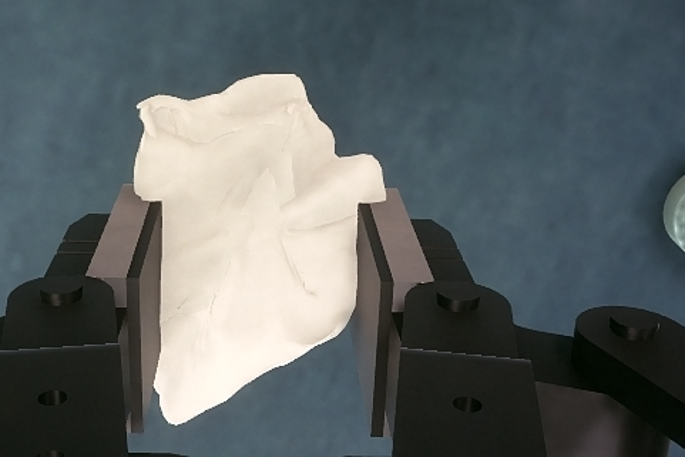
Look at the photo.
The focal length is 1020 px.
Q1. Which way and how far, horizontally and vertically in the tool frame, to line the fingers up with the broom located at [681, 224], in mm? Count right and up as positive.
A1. 88, -16

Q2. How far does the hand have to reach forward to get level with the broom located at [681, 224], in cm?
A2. 5.5

